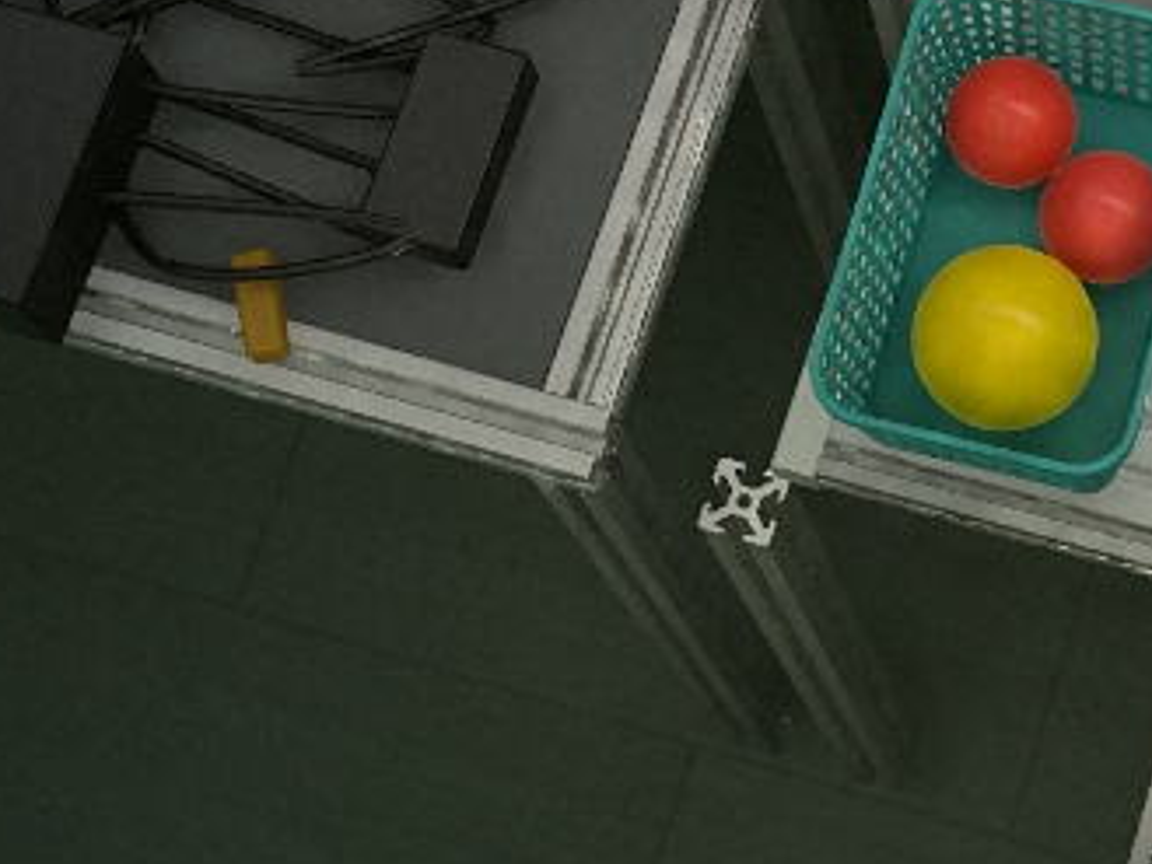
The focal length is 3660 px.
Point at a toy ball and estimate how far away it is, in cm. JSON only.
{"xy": [1013, 327], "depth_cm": 183.0}
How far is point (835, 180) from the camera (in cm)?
234.3
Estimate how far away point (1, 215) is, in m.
1.925
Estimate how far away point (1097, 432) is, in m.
1.906
